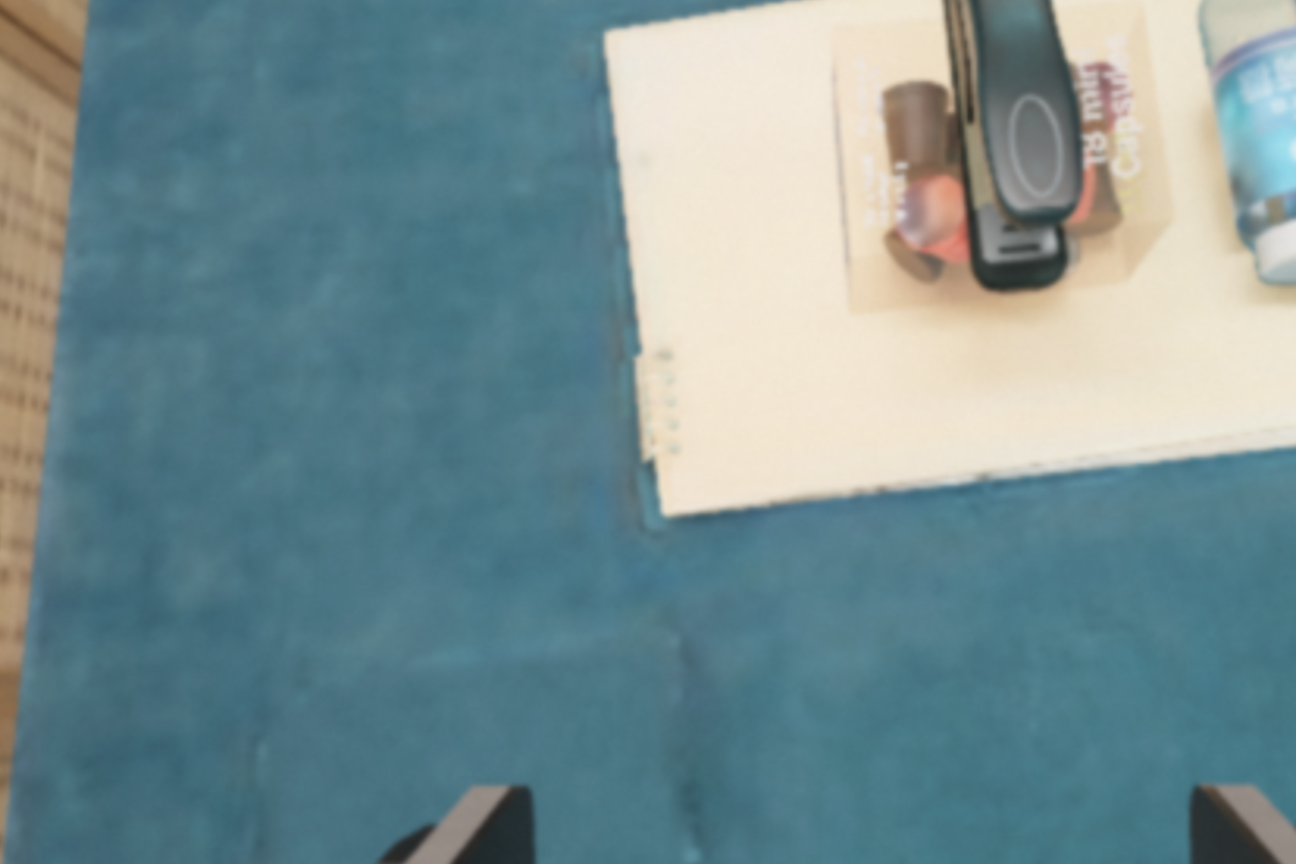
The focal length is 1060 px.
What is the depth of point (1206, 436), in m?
0.413
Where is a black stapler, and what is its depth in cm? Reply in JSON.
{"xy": [1025, 173], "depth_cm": 31.5}
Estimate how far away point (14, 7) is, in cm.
80.7
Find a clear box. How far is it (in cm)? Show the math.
Pixel: (893, 82)
Edge pixels: (901, 22), (933, 306)
Apparent size = √((933 - 901)² + (306 - 22)²) = 286 px
Actual size ≈ 10.7 cm
Distance from the camera = focal length × actual size / apparent size = 1060 × 10.7 / 286 = 39.7 cm
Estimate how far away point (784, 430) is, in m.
0.421
